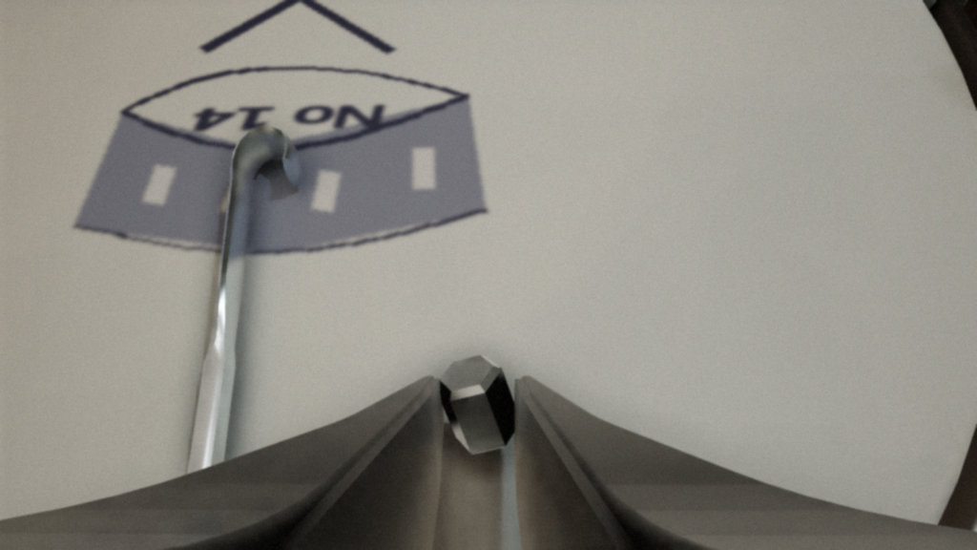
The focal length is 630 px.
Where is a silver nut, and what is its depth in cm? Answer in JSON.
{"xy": [474, 392], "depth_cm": 9.5}
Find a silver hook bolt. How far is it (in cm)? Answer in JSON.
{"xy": [233, 267], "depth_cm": 12.2}
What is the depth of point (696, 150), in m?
0.151
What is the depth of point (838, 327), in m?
0.128
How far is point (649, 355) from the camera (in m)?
0.124
